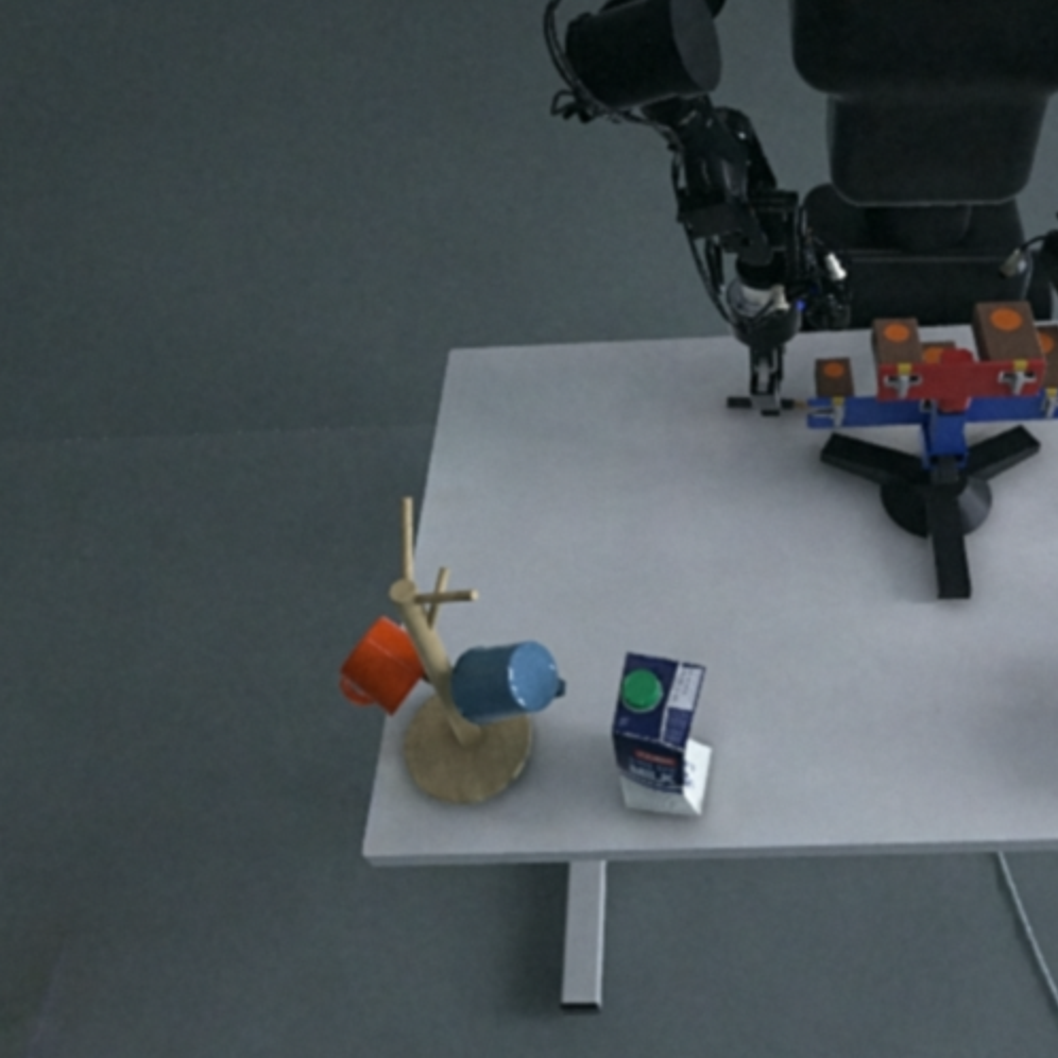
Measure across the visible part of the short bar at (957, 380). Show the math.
Actual size: about 14.8 cm
Opposite edges: (877, 380), (1040, 380)
Size in the image = 1040 - 877 = 163 px
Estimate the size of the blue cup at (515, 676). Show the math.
Actual size: about 8.9 cm
Opposite edges: (450, 692), (556, 667)
Size in the image = sqrt((556 - 450)^2 + (692 - 667)^2) = 109 px
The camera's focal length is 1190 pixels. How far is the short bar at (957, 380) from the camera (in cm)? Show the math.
Depth = focal length * actual size / size in the image = 1190 * 14.8 / 163 = 108.0 cm
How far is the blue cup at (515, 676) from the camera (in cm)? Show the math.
Depth = focal length * actual size / size in the image = 1190 * 8.9 / 109 = 97.2 cm
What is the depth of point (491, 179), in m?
2.83
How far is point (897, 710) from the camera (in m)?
1.10
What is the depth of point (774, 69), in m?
3.05
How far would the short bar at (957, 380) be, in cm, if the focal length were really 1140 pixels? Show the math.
Depth = focal length * actual size / size in the image = 1140 * 14.8 / 163 = 103.5 cm
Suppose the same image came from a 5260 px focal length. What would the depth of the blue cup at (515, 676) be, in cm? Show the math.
Depth = focal length * actual size / size in the image = 5260 * 8.9 / 109 = 429.5 cm
